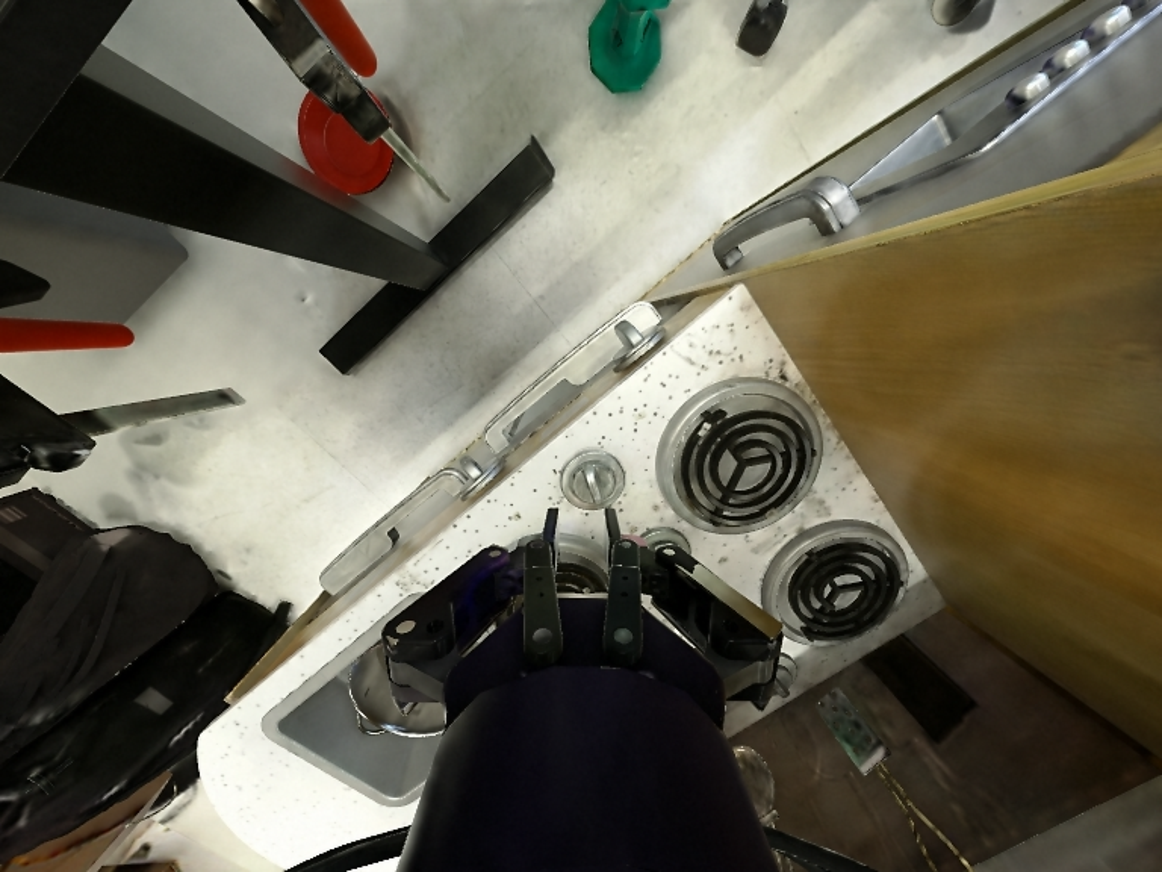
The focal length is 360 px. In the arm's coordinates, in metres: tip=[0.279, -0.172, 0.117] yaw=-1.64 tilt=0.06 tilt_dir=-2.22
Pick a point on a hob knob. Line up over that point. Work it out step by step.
Hob knob: pixel (587, 483)
Spot straight below the gripper: (576, 475)
Gap right in the picture ≈ 0.008 m
Gap up in the picture ≈ -0.003 m
Picture right, in the arm's axes = (cos(yaw), sin(yaw)) = (cos(-1.64), sin(-1.64)) = (-0.069, -0.998)
Picture up, in the arm's axes = (-sin(yaw), cos(yaw)) = (0.998, -0.069)
Move = gap right × picture right + gap up × picture up = 0.008 × (-0.069, -0.998) + (-0.003) × (0.998, -0.069) = (-0.004, -0.008) m
New position = tip + move = (0.279, -0.172) + (-0.004, -0.008) = (0.275, -0.180) m
Distance to move = √((-0.004)² + (-0.008)²) = 0.009 m
Lined up already (within 0.02 m)? 0.009 < 0.02, so yes
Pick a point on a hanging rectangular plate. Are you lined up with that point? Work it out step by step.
Hanging rectangular plate: pixel (864, 765)
Spot straight below the gripper: (576, 475)
Gap right in the picture ≈ 0.216 m
Gap up in the picture ≈ -0.208 m
Picture right, in the arm's axes = (cos(yaw), sin(yaw)) = (cos(-1.64), sin(-1.64)) = (-0.069, -0.998)
Picture up, in the arm's axes = (-sin(yaw), cos(yaw)) = (0.998, -0.069)
Move = gap right × picture right + gap up × picture up = 0.216 × (-0.069, -0.998) + (-0.208) × (0.998, -0.069) = (-0.222, -0.201) m
New position = tip + move = (0.279, -0.172) + (-0.222, -0.201) = (0.057, -0.373) m
Distance to move = √((-0.222)² + (-0.201)²) = 0.299 m
Lined up (within 0.02 m)? 0.299 ≥ 0.02, so no
